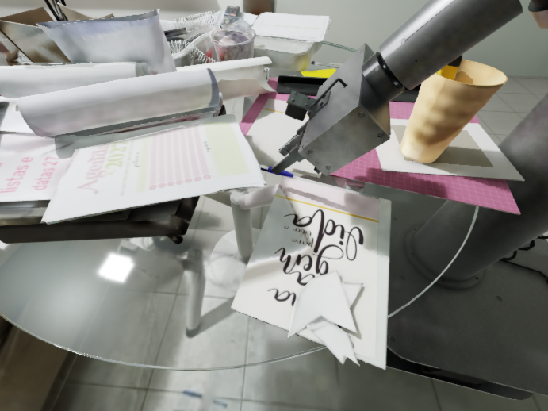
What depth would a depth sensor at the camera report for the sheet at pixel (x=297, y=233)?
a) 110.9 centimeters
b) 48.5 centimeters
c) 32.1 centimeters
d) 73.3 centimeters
c
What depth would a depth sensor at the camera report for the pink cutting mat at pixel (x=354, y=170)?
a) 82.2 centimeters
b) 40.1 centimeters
b
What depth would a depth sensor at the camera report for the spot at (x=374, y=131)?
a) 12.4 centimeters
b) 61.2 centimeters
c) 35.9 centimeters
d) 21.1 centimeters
d
